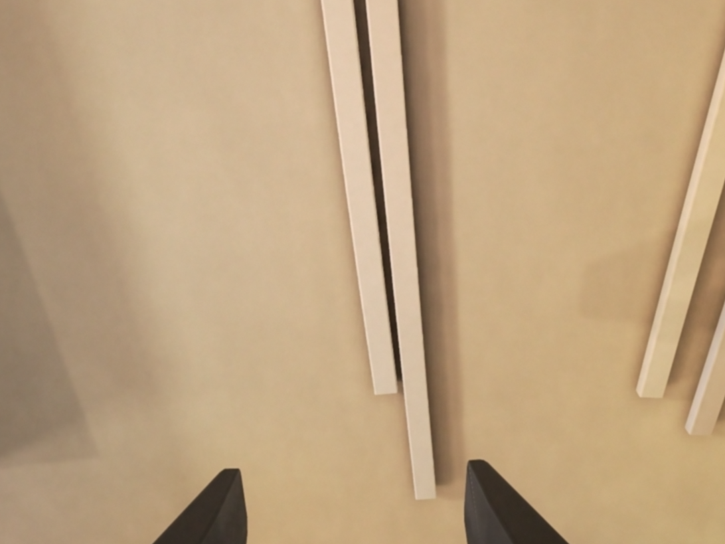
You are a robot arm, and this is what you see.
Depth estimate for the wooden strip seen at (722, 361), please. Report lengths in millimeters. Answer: 151 millimeters or so.
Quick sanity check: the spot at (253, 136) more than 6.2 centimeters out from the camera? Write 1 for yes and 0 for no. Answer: 1
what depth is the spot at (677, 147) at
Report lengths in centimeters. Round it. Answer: The spot at (677, 147) sits about 13 centimeters away.
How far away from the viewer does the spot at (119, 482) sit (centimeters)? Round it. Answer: Close to 18 centimeters.
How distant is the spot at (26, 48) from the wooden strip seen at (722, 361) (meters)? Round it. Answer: ~0.17 meters
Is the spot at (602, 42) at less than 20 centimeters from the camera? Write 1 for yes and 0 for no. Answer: 1
